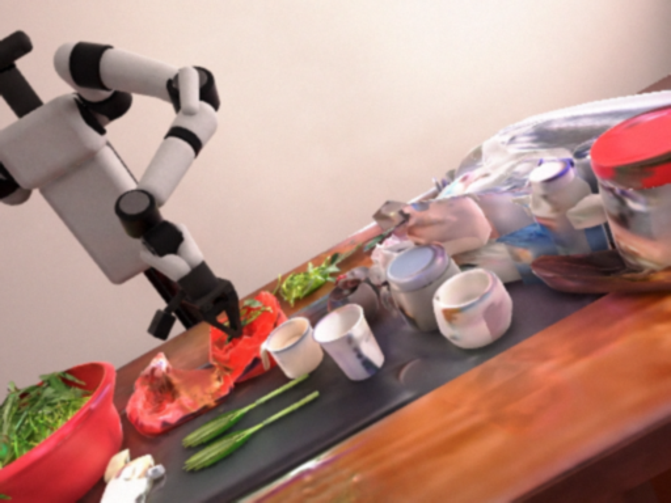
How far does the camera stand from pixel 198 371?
1072 millimetres

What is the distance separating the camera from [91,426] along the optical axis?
3.001 feet

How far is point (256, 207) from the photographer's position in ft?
9.181

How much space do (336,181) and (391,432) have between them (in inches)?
85.76

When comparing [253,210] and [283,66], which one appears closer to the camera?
[283,66]

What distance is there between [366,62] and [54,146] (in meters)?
1.712

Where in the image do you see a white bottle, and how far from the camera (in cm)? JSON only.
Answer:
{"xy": [556, 215], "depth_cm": 74.1}

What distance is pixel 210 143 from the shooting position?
2.662 m

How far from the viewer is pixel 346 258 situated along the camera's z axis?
118.6 centimetres

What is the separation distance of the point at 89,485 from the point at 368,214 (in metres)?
2.110

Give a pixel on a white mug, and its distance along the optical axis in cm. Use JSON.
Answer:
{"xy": [302, 353], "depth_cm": 89.3}

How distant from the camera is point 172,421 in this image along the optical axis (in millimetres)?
977

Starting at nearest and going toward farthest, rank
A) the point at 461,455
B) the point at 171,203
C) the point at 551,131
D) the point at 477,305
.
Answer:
the point at 461,455 → the point at 477,305 → the point at 551,131 → the point at 171,203

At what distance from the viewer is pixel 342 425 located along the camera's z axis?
77.3cm

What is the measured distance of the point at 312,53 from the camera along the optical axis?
2.594m

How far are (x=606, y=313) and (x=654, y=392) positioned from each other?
0.138 metres

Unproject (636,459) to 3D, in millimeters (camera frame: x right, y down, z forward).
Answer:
(281, 194, 554)

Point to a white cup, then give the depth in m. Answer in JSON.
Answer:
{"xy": [354, 356], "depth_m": 0.811}

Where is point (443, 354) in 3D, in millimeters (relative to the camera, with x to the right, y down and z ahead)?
(144, 137, 792)

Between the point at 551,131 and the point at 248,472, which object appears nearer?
the point at 248,472
